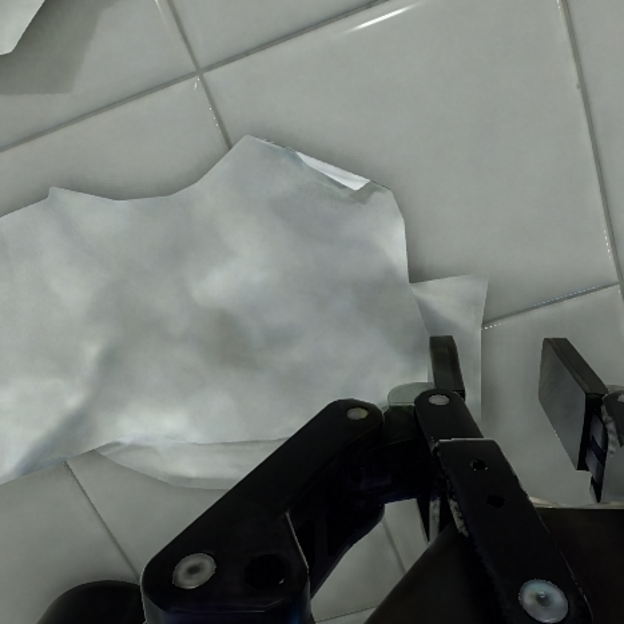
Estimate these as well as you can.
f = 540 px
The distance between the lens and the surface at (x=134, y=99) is 17.8 centimeters.
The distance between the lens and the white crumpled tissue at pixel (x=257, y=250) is 18.0 centimeters.
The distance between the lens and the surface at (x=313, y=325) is 18.6 centimeters.
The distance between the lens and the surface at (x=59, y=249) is 18.8 centimeters.
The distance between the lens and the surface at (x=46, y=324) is 19.4 centimeters.
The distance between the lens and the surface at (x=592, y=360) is 18.7 centimeters.
